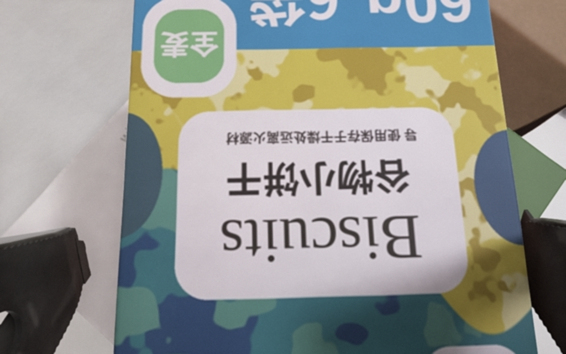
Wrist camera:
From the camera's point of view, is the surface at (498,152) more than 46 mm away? Yep
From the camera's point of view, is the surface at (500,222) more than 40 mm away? Yep
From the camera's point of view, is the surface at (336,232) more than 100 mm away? Nope
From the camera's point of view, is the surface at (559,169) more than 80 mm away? Yep
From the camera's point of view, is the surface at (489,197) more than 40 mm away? Yep
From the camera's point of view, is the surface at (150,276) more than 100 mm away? Nope
